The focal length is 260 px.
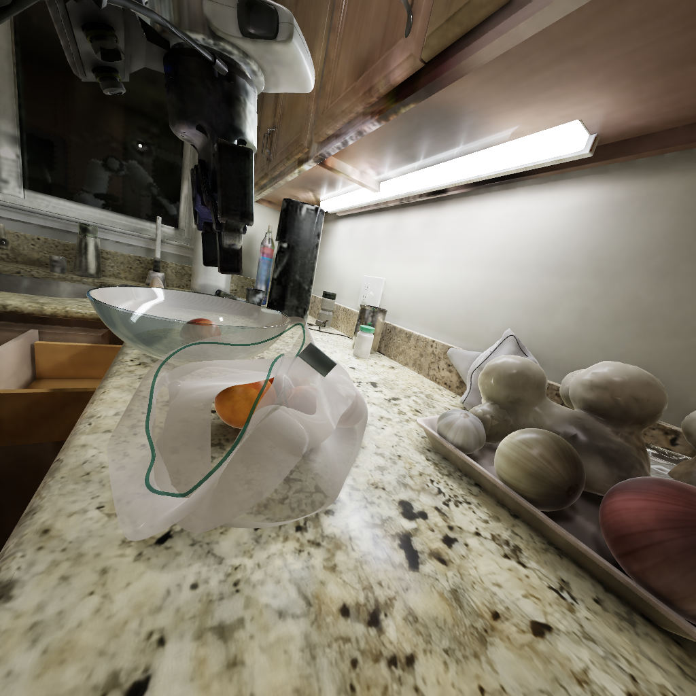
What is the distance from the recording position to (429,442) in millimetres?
365

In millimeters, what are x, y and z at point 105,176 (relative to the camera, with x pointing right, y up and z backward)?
(-978, 693, -1064)

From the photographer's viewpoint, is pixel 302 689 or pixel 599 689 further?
pixel 599 689

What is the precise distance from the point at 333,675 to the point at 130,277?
4.694ft

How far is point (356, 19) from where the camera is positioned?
1.670 ft

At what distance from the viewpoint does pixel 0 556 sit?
153mm

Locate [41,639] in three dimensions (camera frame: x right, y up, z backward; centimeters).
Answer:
(-14.3, -13.7, -12.3)

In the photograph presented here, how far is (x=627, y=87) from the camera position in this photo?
32.6 centimetres

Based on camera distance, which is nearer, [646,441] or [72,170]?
[646,441]

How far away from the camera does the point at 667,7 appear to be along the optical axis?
24.3cm

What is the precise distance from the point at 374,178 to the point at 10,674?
928mm

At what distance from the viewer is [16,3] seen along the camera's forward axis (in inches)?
4.20

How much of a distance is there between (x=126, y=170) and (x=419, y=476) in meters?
1.546

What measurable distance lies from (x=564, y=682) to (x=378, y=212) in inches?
40.82

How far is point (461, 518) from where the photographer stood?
252 mm

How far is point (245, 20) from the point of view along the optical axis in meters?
0.196

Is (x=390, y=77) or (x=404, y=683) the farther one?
(x=390, y=77)
